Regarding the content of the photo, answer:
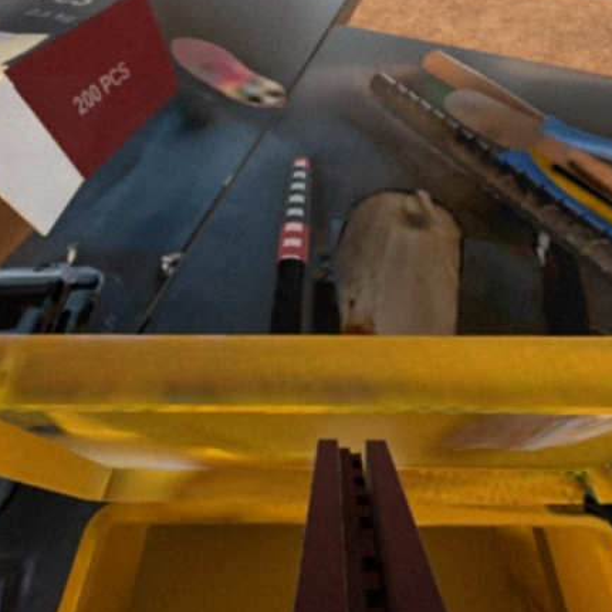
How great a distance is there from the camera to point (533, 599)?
5.84 inches

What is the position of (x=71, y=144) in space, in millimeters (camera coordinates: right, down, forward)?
(-170, -121, 249)

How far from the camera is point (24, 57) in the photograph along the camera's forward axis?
0.196 m

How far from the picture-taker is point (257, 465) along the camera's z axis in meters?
0.142

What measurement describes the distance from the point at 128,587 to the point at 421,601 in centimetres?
16.1

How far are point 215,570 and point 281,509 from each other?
0.164 ft

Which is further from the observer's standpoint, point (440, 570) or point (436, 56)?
point (436, 56)

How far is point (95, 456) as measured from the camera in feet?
0.444

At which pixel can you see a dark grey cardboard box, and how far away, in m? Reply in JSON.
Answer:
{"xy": [41, 112], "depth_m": 0.220}

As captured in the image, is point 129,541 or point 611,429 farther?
point 129,541

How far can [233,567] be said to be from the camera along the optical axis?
6.92 inches

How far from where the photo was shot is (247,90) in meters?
0.292

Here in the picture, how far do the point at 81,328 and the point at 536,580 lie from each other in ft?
0.677

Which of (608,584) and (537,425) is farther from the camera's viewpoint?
(608,584)

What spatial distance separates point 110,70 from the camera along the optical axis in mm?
247

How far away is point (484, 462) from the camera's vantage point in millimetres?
131

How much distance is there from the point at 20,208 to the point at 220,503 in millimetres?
209

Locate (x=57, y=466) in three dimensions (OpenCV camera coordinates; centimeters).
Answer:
(-7.0, 4.1, 12.5)

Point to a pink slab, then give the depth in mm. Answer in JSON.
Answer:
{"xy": [200, 60], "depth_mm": 310}
